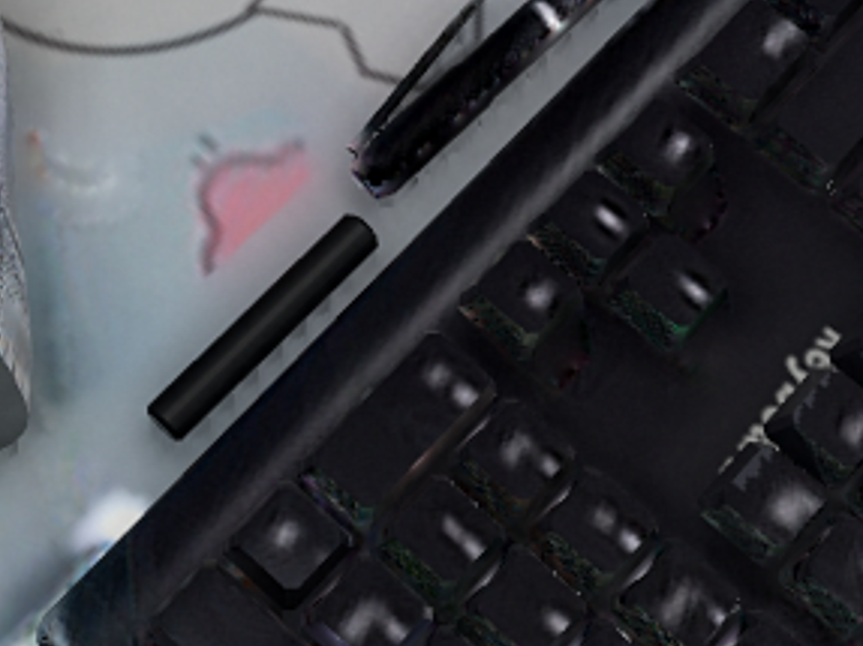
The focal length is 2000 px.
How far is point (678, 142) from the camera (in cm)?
37.0
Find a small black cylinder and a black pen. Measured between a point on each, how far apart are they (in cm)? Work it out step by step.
Small black cylinder: at (272, 332), depth ≈ 36.4 cm
Black pen: at (527, 37), depth ≈ 38.3 cm
Gap in the image plane ≈ 7.3 cm
Depth gap = 38.3 - 36.4 = 1.9 cm
Straight-line distance = sqrt(gap in the image plane^2 + depth gap^2) = sqrt(7.3^2 + 1.9^2) = 7.5 cm
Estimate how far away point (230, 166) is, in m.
0.380
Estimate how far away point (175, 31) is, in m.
0.387
